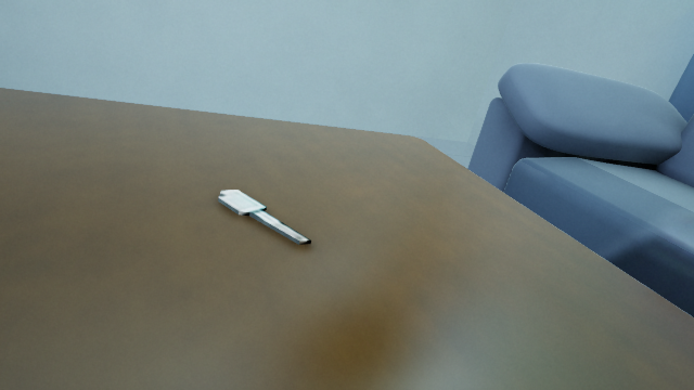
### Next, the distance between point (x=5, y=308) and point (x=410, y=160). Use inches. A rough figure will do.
About 17 inches.

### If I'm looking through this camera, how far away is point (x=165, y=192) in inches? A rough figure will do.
About 14 inches.

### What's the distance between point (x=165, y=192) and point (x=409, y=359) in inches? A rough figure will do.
About 9 inches.

